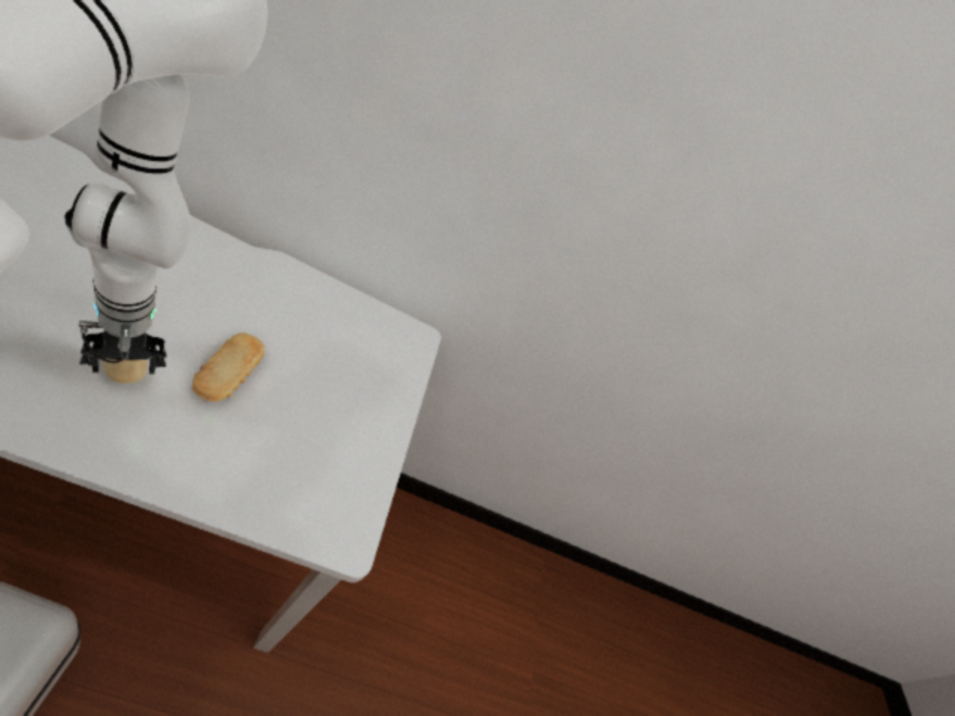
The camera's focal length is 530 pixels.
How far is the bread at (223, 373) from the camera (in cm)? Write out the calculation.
Actual span: about 15.2 cm
Opposite edges: (200, 398), (257, 337)
Span in the image = sqrt((257 - 200)^2 + (398 - 337)^2) = 83 px
Distance = focal length * actual span / span in the image = 530 * 15.2 / 83 = 97.1 cm
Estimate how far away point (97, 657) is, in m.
1.20
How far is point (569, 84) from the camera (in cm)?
85.4
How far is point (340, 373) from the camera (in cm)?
104.9
